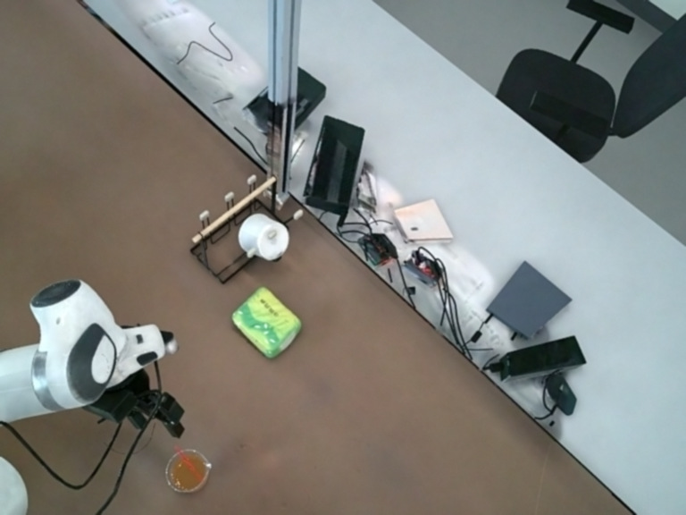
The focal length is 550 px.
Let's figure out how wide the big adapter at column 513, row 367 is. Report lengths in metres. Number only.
0.07
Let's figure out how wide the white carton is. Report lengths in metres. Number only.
0.13
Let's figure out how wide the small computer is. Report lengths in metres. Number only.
0.14
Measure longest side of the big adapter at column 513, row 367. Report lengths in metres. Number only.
0.23
